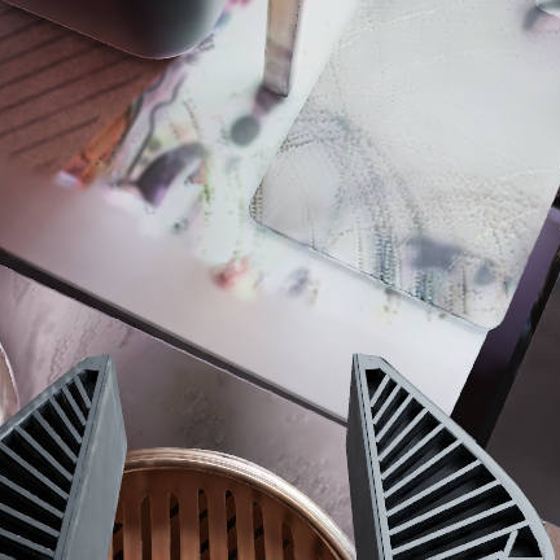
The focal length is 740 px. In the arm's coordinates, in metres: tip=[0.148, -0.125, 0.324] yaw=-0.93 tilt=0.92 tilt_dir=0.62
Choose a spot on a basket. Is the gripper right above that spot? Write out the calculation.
Basket: pixel (305, 517)
Spot straight below the gripper: (250, 433)
Error right in the image ≈ 0.024 m
Error up in the image ≈ -0.040 m
Image right, in the arm's axes = (cos(yaw), sin(yaw)) = (cos(-0.93), sin(-0.93)) = (0.598, -0.802)
Image up, in the arm's axes = (-sin(yaw), cos(yaw)) = (0.802, 0.598)
Move = error right × image right + error up × image up = 0.024 × (0.598, -0.802) + (-0.040) × (0.802, 0.598) = (-0.018, -0.043) m
Goal = tip + move = (0.148, -0.125) + (-0.018, -0.043) = (0.130, -0.168) m
Distance to move = √((-0.018)² + (-0.043)²) = 0.047 m
Lined up (within 0.02 m)? 0.047 ≥ 0.02, so no
